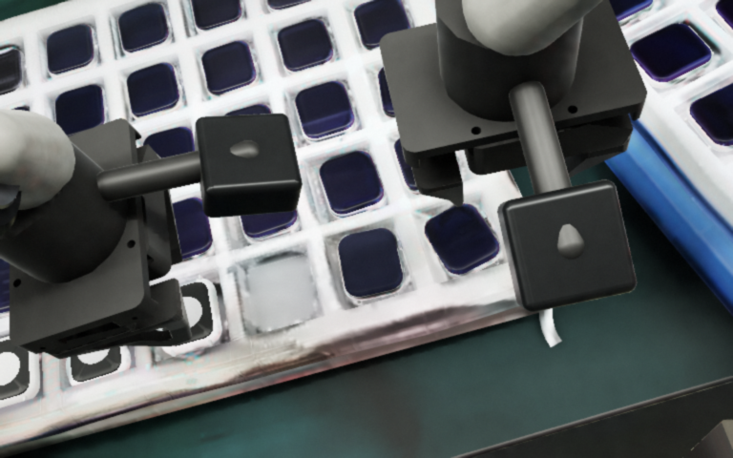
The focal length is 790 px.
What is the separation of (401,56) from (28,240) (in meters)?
0.17

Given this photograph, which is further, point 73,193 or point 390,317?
point 390,317

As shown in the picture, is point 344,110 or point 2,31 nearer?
point 344,110

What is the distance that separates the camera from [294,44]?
22.12 inches

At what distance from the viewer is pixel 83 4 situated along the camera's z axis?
0.61m

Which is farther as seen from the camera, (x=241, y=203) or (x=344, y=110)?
(x=344, y=110)

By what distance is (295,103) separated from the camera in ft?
1.78

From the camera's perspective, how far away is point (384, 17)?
0.56 metres

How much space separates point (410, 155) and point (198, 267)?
0.21 m

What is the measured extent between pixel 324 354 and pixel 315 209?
9.2 cm

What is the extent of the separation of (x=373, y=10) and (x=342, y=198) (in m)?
0.15

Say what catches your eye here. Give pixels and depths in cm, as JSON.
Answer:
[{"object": "blue tray", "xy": [672, 209], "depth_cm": 47.1}, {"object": "dark watch", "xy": [370, 252], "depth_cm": 48.2}]

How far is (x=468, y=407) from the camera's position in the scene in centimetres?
48.2

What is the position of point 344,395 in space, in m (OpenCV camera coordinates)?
(-0.014, 0.105, 0.496)

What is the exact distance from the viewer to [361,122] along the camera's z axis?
536 mm

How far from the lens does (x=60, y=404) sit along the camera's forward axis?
1.499ft

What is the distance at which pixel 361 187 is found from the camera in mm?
503

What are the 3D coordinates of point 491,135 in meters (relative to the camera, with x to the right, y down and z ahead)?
(0.051, -0.038, 0.321)
